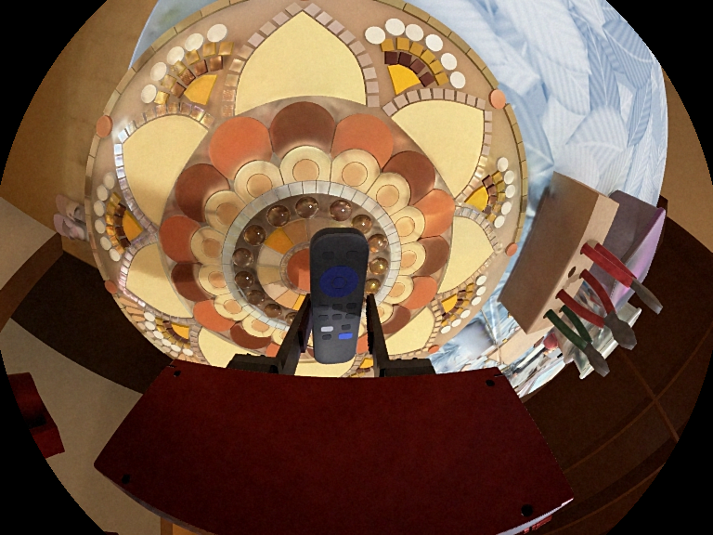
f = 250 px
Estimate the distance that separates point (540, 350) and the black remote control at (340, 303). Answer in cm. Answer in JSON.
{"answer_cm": 65.3}
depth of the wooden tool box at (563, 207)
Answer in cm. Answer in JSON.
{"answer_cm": 22.5}
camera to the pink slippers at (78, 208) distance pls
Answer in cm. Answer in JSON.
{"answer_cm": 65.2}
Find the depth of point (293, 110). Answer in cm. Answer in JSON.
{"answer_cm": 14.9}
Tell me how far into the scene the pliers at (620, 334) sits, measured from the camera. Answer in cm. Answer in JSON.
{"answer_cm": 16.5}
